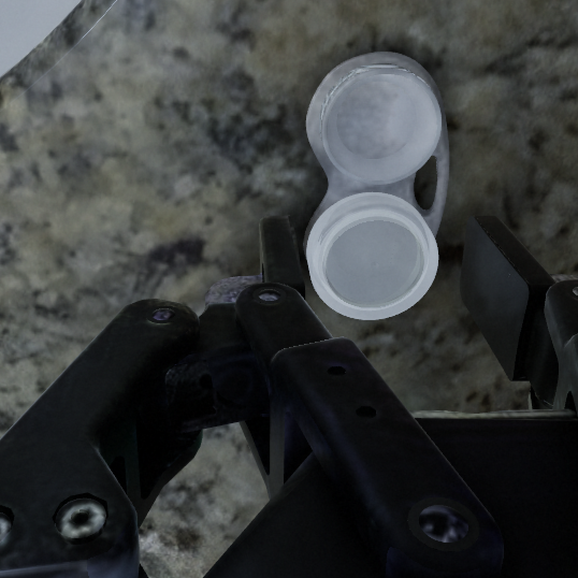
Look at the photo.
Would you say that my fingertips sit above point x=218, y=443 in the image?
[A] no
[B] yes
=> B
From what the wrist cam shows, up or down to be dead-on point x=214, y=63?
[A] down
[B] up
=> B
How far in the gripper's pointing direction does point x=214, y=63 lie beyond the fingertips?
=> 1.3 cm.
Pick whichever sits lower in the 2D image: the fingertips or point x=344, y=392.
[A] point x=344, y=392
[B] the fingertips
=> A
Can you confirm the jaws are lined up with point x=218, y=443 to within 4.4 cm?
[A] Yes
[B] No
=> B
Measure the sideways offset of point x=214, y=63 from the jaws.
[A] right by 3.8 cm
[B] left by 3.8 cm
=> B
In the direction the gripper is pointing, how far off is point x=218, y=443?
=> 1.3 cm.
